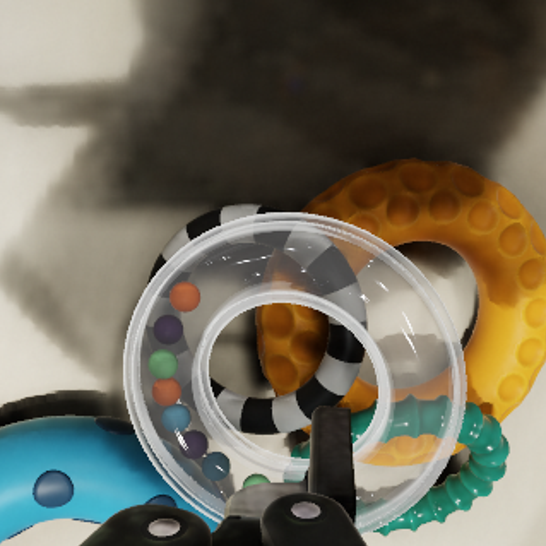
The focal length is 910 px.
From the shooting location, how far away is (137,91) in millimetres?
235

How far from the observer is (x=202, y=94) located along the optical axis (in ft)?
0.782

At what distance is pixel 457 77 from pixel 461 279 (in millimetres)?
58

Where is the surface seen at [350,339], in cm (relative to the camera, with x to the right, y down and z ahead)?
(1.9, 1.6, 22.3)

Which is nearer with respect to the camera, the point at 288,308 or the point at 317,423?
the point at 317,423

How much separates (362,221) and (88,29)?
0.270 ft

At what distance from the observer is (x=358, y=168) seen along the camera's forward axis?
25.2 cm

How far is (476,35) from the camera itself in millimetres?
251

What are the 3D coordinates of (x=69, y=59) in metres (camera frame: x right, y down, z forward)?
(-0.050, -0.052, 0.229)

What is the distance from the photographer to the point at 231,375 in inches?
10.17

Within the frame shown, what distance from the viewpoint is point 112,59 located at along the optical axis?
0.760 ft

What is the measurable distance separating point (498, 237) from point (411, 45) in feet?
0.187

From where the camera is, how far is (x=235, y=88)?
24.0 centimetres

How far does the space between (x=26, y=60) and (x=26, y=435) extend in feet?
0.302

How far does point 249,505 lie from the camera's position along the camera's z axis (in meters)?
0.133

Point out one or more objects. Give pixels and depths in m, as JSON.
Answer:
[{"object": "orange ring", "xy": [385, 190], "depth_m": 0.233}]

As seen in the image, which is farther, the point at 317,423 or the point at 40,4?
the point at 40,4
